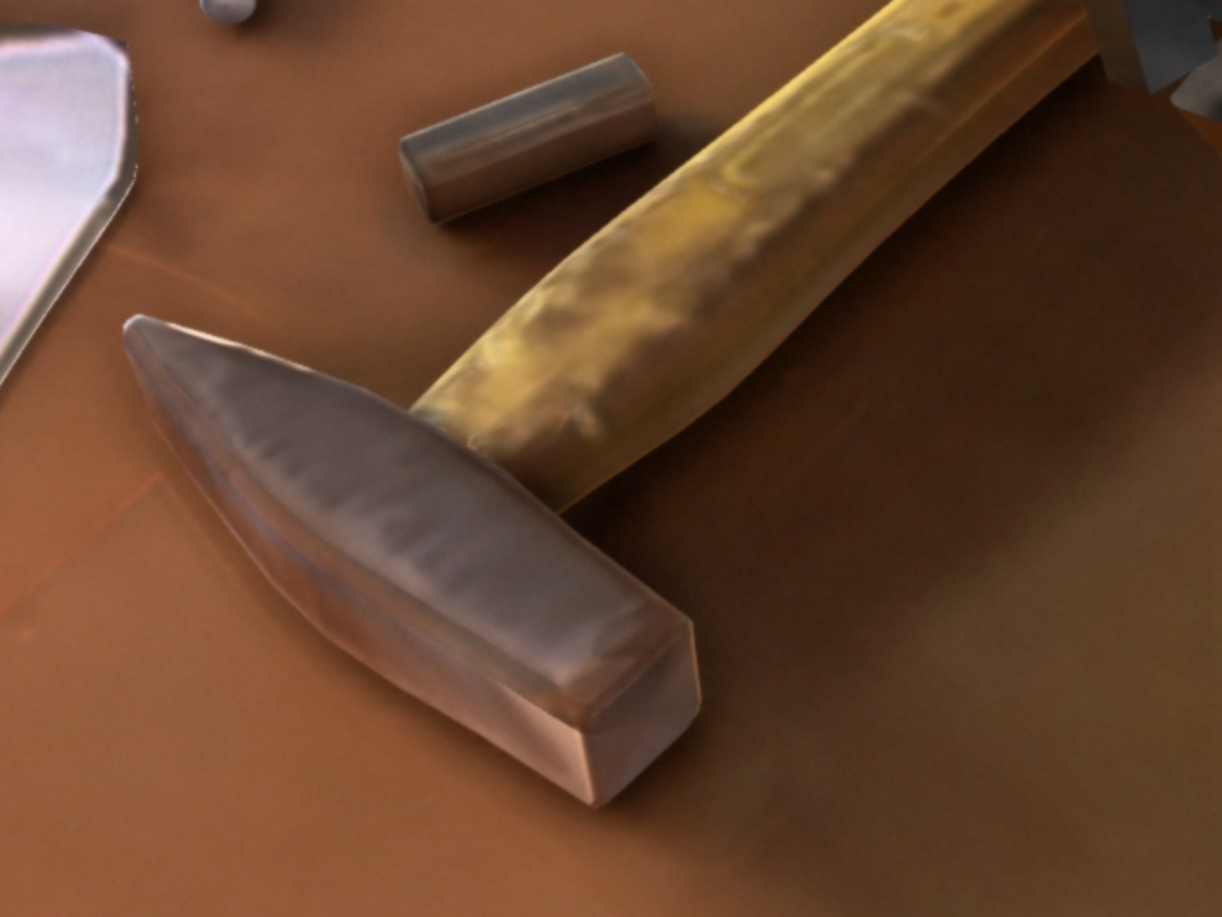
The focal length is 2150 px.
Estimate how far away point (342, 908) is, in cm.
27.5
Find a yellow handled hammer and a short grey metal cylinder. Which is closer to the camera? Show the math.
Yellow handled hammer: pixel (661, 310), depth ~ 30.1 cm
Short grey metal cylinder: pixel (583, 108), depth ~ 34.8 cm
Comparison: 30.1 < 34.8
Closer: yellow handled hammer
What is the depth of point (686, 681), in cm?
27.1
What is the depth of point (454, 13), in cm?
39.2
